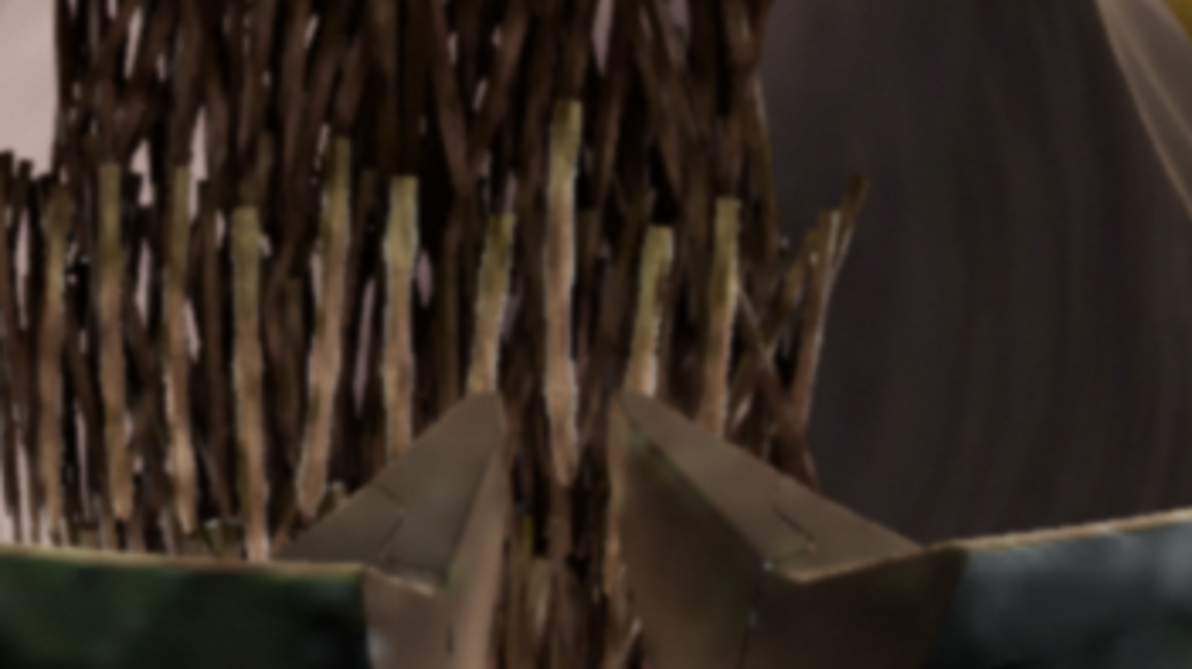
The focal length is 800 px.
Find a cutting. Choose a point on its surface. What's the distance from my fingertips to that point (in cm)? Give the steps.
Where the fingertips would meet: at (554, 427), depth ~ 11.1 cm
Cutting: at (568, 127), depth ~ 16.7 cm
Forward = object depth - fingertip depth = 16.7 - 11.1 = 5.6 cm
Right of the fingertips ~ 0.7 cm
Down from the fingertips ~ -5.9 cm
Total distance = sqrt(forward**2 + right**2 + down**2) = sqrt(5.6**2 + 0.7**2 + (-5.9)**2) = 8.2 cm
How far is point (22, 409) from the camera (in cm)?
17.9
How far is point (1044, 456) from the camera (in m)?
0.187
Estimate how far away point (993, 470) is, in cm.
20.1
